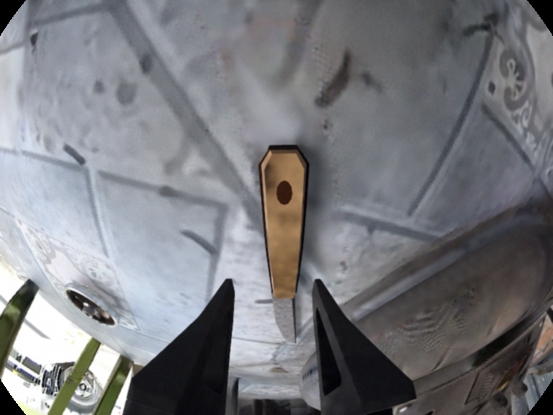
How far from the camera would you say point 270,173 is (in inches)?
3.54

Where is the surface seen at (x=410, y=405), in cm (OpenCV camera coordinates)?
(11.2, 16.6, 11.1)

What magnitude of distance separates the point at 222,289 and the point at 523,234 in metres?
0.225

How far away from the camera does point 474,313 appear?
9.2 cm

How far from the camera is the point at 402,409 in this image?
112 millimetres

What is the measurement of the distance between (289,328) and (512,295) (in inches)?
7.25

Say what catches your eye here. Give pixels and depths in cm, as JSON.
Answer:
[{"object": "round cover", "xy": [98, 302], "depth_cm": 15.9}, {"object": "knife", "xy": [284, 220], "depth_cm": 10.3}]

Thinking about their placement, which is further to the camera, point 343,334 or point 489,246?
point 489,246

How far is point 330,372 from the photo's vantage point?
0.290 ft

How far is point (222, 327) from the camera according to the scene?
0.334 ft

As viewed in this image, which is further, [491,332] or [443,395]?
[443,395]

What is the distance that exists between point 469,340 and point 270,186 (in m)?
0.161

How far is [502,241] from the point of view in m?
0.110

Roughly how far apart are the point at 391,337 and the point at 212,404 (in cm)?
12.3

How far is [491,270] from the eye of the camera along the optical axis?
0.098 m

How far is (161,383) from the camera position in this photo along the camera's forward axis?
4.7 cm

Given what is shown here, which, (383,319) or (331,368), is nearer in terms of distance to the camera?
(331,368)

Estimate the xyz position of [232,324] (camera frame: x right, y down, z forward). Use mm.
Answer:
(-24, 64, 109)
